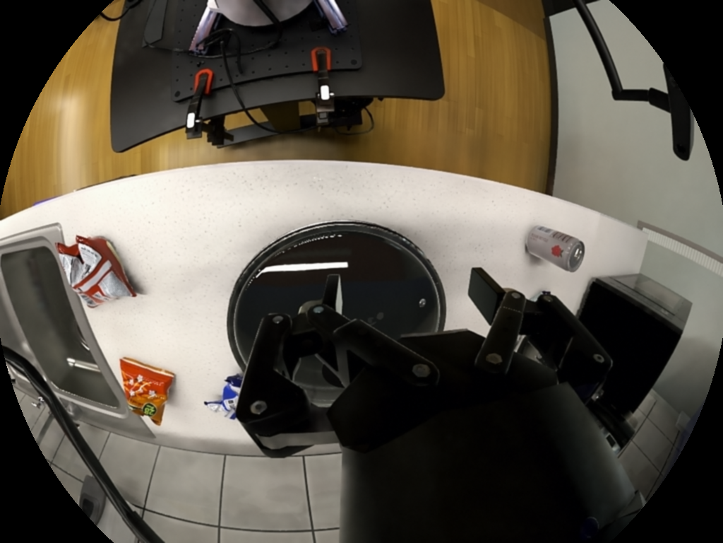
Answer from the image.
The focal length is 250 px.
**Question:** What distance lies between the soda can and the tips of the gripper, in cm?
**Answer:** 33.2

**Question:** Is pixel (468,305) within a radius of 60 cm around the gripper fingertips? Yes or no?
**Answer:** yes

**Question:** can u tell if pixel (474,230) is left or right of gripper
**Answer:** right

**Question:** Still short of pixel (403,240) after the jaws advance 4 cm straight ahead? Yes or no?
**Answer:** yes

